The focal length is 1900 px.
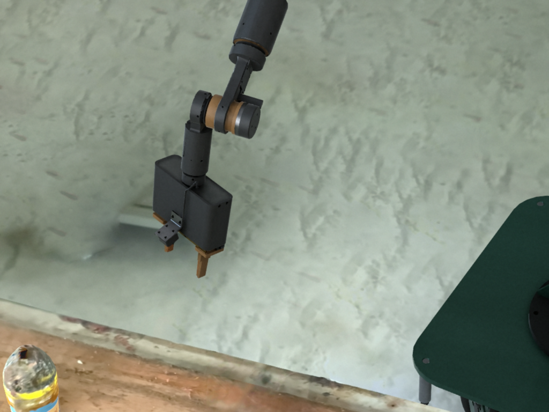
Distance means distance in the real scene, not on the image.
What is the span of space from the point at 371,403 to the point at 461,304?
848mm

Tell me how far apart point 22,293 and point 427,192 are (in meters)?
0.805

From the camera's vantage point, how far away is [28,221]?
3668 mm

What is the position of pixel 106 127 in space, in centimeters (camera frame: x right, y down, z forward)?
(-34.2, -16.0, 388.0)

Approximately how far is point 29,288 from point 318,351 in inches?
22.10

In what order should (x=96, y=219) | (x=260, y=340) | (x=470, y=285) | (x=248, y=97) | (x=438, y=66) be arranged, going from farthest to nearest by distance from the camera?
(x=438, y=66), (x=96, y=219), (x=260, y=340), (x=470, y=285), (x=248, y=97)

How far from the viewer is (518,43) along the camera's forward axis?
4052mm

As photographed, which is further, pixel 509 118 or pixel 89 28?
pixel 89 28

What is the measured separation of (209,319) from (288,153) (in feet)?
1.602

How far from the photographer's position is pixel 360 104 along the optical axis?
3.911 meters

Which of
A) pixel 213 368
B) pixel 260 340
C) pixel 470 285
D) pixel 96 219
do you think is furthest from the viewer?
pixel 96 219

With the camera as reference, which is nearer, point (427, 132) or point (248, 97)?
point (248, 97)

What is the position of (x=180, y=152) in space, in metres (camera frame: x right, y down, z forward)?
(-0.189, -0.108, 3.813)

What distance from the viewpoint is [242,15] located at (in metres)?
2.880

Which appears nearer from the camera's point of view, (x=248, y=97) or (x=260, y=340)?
(x=248, y=97)

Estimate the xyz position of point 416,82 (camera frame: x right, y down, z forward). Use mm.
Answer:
(296, -256, 3959)

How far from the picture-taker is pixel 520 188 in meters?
3.698

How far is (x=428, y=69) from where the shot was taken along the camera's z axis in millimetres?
3993

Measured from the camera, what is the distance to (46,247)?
3.611 meters

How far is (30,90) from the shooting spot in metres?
3.980

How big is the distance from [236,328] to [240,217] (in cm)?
30.0

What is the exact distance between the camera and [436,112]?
12.736ft

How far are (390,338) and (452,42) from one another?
35.45 inches
